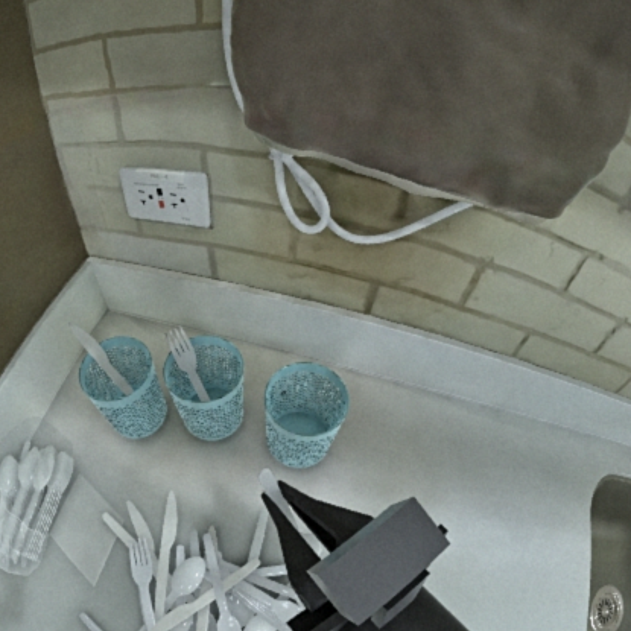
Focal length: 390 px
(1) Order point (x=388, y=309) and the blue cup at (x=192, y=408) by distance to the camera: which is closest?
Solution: the blue cup at (x=192, y=408)
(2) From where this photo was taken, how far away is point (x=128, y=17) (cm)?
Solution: about 26.7 centimeters
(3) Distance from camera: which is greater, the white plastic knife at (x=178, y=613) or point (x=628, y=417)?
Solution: point (x=628, y=417)
